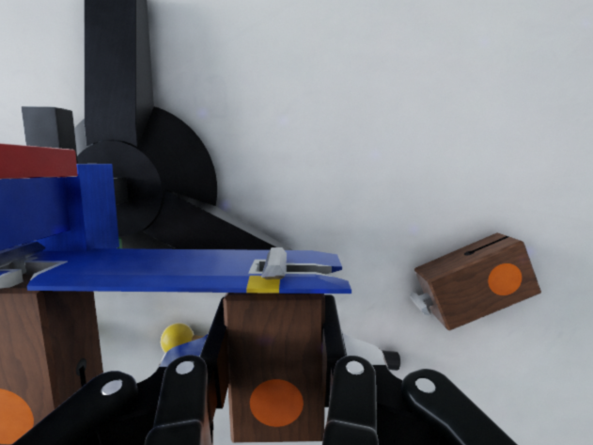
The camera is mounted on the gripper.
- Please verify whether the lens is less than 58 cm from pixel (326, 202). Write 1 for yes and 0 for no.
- 1
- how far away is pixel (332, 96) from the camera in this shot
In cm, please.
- 23.3 cm
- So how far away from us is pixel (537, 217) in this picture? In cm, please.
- 24.7 cm
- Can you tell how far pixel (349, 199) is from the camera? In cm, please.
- 24.5 cm
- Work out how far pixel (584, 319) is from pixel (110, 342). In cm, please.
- 37.4 cm
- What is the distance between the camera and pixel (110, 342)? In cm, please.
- 26.5 cm
